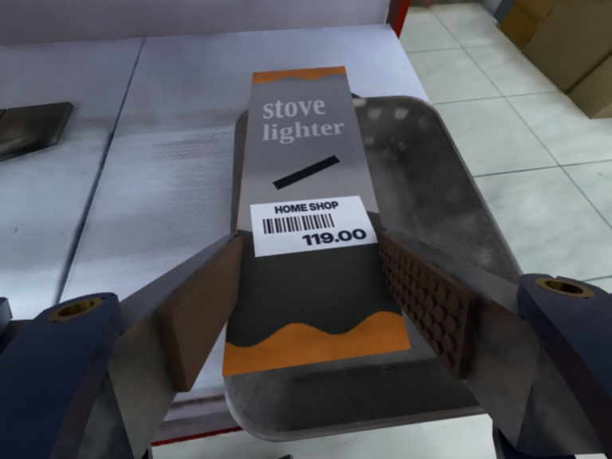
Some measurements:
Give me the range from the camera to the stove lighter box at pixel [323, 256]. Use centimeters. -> Roughly 9.0 centimeters.
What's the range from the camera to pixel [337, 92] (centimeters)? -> Roughly 14.4 centimeters.
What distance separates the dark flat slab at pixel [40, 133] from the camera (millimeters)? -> Roughly 321 millimeters from the viewpoint.
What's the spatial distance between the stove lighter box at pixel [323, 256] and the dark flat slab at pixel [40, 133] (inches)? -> It's about 18.7 inches.
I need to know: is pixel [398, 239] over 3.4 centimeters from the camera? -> Yes.
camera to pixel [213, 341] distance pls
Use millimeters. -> It's about 60 millimeters away.
